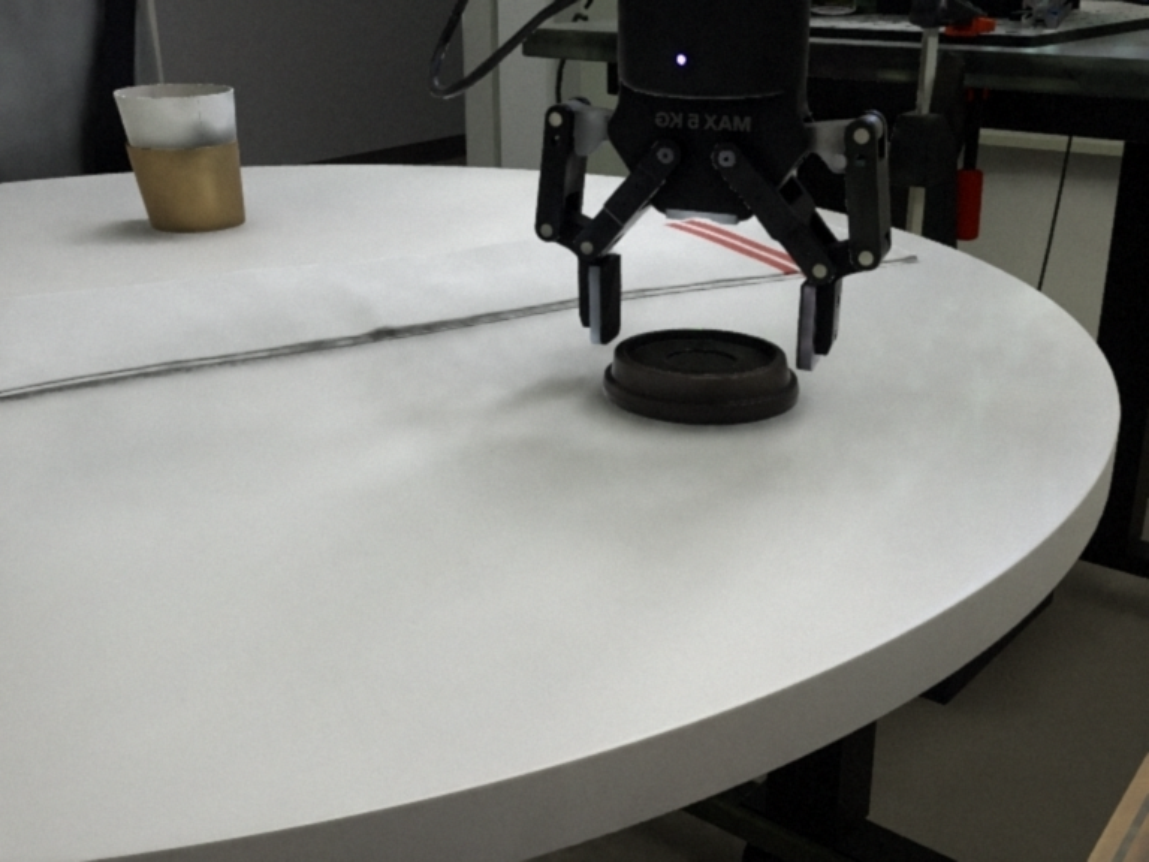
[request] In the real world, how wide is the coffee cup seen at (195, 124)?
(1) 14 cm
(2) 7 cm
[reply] (2)
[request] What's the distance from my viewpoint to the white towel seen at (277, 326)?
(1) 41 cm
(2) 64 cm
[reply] (2)
